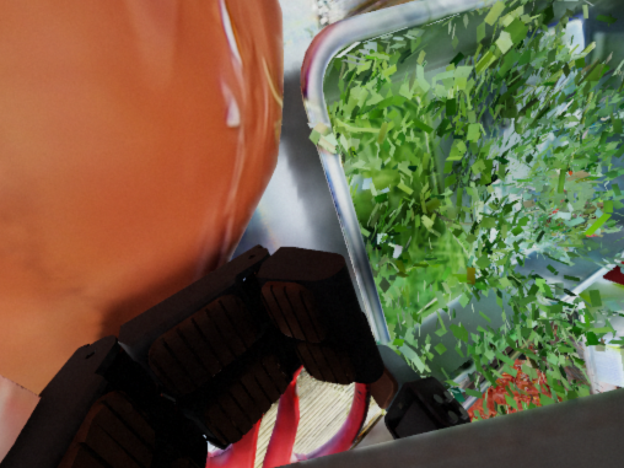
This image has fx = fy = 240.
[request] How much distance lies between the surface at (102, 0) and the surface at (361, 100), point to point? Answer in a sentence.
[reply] distance from the surface at (102, 0) to the surface at (361, 100) is roughly 114 millimetres
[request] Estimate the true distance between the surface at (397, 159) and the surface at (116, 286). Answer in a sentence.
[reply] Going straight from the surface at (397, 159) to the surface at (116, 286) covers 193 millimetres.
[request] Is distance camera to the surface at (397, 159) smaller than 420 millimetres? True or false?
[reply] true
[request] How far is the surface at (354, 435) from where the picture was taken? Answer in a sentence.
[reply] The surface at (354, 435) has a depth from the camera of 135 millimetres.
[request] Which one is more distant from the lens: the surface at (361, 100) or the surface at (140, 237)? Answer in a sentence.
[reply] Of the surface at (361, 100) and the surface at (140, 237), the one farther from the camera is the surface at (361, 100).
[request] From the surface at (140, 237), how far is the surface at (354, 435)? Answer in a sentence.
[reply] The straight-line distance between the surface at (140, 237) and the surface at (354, 435) is 147 millimetres.
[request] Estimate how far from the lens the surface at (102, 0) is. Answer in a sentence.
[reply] Seen from the camera, the surface at (102, 0) lies at a depth of 56 millimetres.
